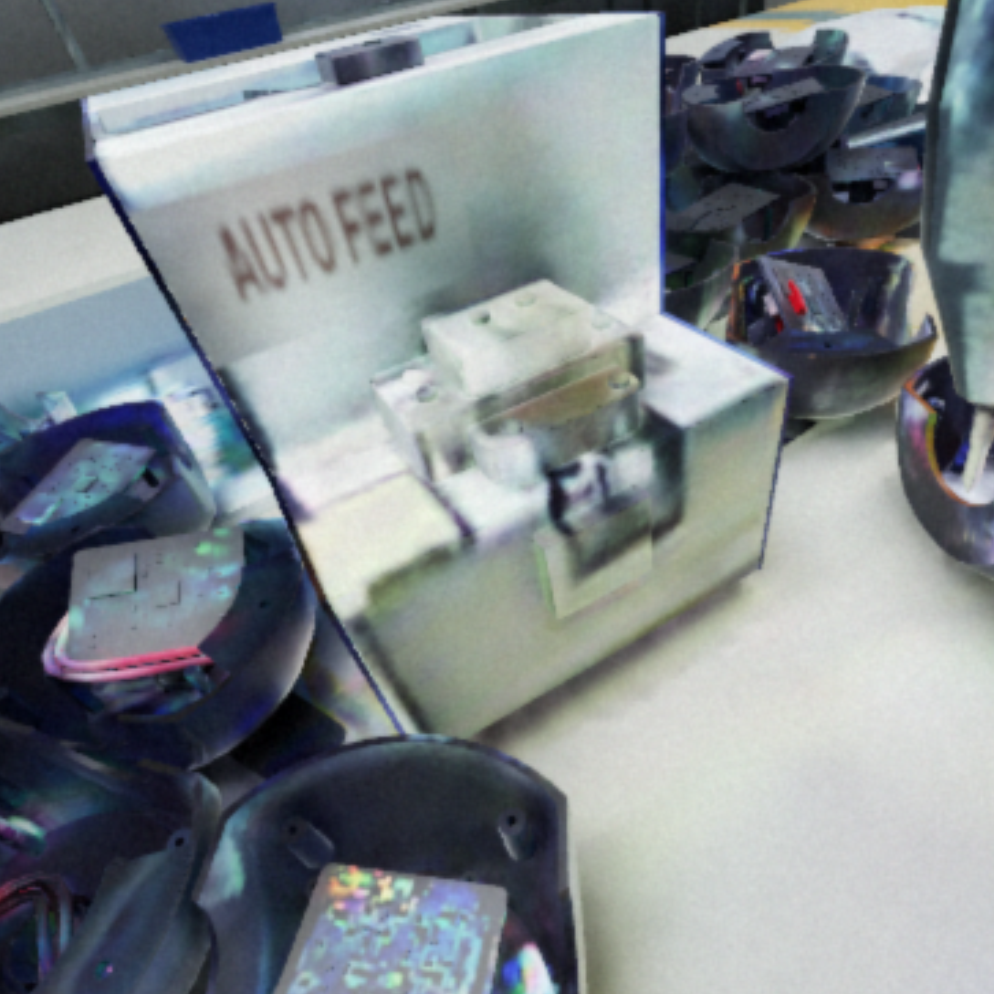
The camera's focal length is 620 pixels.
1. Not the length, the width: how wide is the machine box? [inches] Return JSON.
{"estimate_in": 4.9}
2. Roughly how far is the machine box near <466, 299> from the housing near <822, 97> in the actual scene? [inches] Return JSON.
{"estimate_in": 12.7}
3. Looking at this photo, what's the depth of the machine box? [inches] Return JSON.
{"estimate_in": 6.1}
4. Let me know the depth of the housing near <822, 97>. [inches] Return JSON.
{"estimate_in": 13.6}
